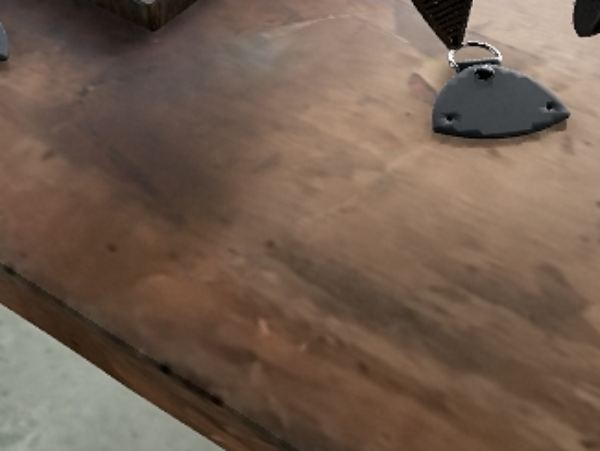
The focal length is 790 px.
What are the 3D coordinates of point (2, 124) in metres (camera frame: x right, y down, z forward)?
(-0.109, -0.038, 0.292)

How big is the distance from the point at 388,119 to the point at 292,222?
0.199 ft

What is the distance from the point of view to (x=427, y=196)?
0.268m

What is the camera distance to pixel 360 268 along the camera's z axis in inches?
9.83

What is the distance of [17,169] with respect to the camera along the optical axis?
0.278 m

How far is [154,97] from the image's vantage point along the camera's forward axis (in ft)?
0.987

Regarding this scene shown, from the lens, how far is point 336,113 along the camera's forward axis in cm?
29.4

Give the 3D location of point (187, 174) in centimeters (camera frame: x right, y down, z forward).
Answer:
(-3.9, -1.8, 27.6)

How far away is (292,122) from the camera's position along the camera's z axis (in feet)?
0.955

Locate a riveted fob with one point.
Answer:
(475, 95)

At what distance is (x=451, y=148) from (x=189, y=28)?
0.124 m

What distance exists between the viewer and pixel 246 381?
0.227 m

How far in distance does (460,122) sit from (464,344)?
0.091 m

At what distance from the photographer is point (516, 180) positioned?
0.272 m
